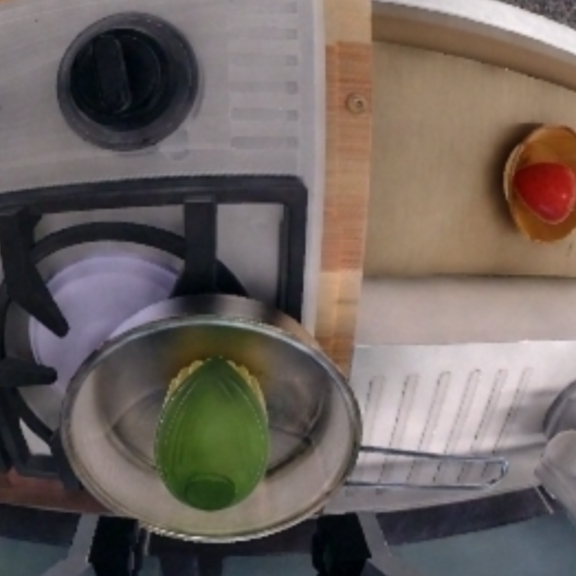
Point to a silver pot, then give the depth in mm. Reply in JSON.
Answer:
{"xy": [135, 381], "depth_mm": 143}

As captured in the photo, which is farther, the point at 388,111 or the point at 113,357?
the point at 388,111

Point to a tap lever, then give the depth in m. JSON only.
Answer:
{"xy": [570, 456], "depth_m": 0.172}

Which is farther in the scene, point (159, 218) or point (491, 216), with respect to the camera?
point (491, 216)

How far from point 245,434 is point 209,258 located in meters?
0.055

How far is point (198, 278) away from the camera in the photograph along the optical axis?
13.4 cm

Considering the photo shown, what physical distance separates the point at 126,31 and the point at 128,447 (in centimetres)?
15.2

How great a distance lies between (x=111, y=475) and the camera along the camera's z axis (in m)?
0.137

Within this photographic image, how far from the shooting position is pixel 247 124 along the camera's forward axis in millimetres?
136

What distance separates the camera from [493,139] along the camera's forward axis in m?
0.253

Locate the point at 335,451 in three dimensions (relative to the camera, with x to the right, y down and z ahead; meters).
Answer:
(0.018, 0.057, 0.143)

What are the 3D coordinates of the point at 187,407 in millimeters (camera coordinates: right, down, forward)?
(-28, 34, 115)

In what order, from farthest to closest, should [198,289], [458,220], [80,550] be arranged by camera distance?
[458,220], [198,289], [80,550]

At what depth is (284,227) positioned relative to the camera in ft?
0.486

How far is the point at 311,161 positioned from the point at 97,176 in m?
0.074

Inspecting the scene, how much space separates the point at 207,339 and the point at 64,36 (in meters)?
0.118

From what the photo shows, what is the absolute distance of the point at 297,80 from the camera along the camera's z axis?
0.436ft

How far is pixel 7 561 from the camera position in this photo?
13.7cm

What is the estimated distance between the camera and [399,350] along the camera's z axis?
19.0 centimetres
